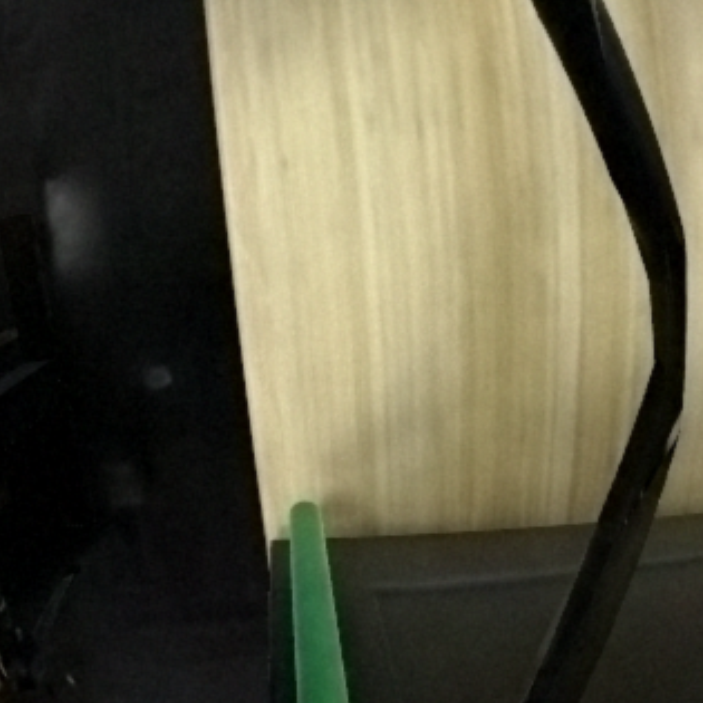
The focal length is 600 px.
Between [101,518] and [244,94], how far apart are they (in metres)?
1.188

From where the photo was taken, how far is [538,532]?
0.967 feet

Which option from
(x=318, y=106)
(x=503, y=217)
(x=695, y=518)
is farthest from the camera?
(x=695, y=518)

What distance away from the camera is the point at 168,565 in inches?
49.43

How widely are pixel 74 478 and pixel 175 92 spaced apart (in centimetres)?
77.8

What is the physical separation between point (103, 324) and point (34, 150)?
38.5 cm

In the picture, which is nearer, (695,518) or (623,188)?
(623,188)

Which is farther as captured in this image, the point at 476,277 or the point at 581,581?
the point at 476,277

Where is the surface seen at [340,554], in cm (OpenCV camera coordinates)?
(-0.4, 9.5, 27.2)

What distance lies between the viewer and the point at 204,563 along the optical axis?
1.264 meters

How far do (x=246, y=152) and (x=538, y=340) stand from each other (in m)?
0.161

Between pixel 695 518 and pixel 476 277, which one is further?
pixel 695 518

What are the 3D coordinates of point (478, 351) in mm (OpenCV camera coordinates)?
(61, -1, 285)

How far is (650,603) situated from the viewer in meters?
0.229

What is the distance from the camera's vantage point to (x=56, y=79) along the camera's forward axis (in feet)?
3.317

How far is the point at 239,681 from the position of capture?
1350mm

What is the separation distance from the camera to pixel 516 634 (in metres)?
0.212

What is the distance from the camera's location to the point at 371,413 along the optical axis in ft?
0.935

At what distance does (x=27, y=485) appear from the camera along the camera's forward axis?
1.174m

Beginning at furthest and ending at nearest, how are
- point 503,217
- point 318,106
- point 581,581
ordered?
point 503,217, point 318,106, point 581,581

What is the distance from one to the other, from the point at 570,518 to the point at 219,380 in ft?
3.122

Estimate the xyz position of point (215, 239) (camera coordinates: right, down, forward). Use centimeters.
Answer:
(-25.5, -21.7, 112.3)

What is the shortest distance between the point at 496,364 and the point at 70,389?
107.5cm
